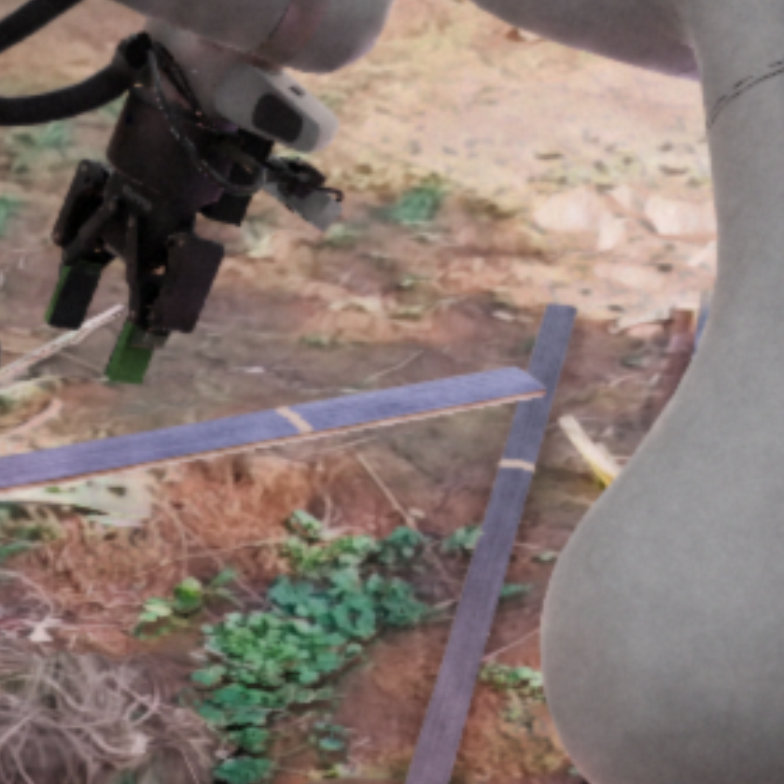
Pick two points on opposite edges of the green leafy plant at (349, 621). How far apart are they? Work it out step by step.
Actual size ≈ 5.2 cm
Opposite edges: (308, 631), (383, 614)
Size in the image = √((383 − 308)² + (631 − 614)²) = 77 px
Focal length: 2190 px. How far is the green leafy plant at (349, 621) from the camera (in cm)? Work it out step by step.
Distance from the camera = focal length × actual size ÷ size in the image = 2190 × 5.2 ÷ 77 = 147.9 cm
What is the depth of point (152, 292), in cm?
133.7
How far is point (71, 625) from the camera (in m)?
1.456
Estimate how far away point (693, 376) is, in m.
0.726
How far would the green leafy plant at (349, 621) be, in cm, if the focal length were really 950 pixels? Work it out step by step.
Distance from the camera = focal length × actual size ÷ size in the image = 950 × 5.2 ÷ 77 = 64.2 cm
